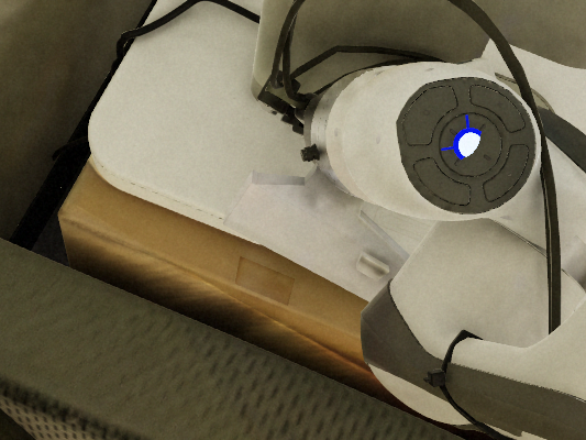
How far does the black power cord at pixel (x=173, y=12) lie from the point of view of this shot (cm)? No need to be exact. 87 cm
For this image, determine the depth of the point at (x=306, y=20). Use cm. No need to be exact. 73 cm
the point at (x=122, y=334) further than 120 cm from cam no
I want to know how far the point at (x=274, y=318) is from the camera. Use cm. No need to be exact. 85 cm
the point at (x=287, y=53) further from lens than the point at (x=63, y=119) no
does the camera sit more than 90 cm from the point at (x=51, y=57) yes
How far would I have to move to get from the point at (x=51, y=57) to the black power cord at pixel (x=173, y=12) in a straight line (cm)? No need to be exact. 45 cm
